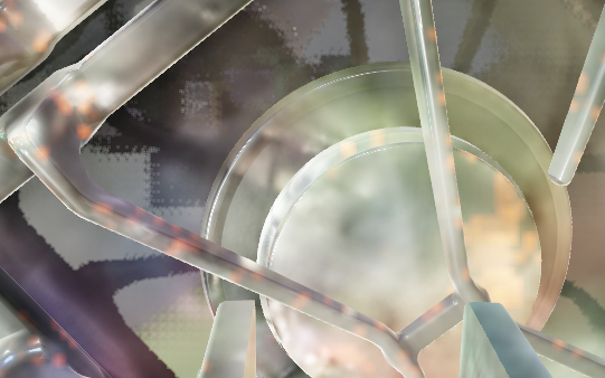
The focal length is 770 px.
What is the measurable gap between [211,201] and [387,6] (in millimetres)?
81

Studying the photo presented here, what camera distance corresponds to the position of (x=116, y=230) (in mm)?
189

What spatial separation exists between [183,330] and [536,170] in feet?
0.421

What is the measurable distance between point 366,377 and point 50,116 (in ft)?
0.400

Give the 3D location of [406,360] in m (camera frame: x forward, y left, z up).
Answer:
(0.207, -0.028, -0.047)

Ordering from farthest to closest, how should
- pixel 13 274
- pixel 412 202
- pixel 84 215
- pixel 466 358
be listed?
pixel 13 274, pixel 412 202, pixel 84 215, pixel 466 358

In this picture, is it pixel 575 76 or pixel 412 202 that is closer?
pixel 412 202

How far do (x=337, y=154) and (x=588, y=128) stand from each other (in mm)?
70

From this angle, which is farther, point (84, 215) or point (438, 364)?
point (438, 364)

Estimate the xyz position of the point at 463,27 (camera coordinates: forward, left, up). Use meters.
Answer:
(0.242, -0.050, 0.050)

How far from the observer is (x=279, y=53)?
0.780 ft

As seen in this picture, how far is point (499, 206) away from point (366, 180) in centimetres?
4.1

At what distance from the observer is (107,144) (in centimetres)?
24.0

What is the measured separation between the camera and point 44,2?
20.1 cm

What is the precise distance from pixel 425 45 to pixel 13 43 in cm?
10.3

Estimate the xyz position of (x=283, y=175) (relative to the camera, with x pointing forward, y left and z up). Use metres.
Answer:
(0.240, 0.006, 0.004)

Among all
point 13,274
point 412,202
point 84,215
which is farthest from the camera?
point 13,274

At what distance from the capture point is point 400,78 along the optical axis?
237 millimetres

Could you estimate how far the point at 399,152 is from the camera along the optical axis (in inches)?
8.73

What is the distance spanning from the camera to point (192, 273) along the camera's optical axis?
25.4cm

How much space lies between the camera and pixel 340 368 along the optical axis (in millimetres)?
237

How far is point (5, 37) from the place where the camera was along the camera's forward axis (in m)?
0.195
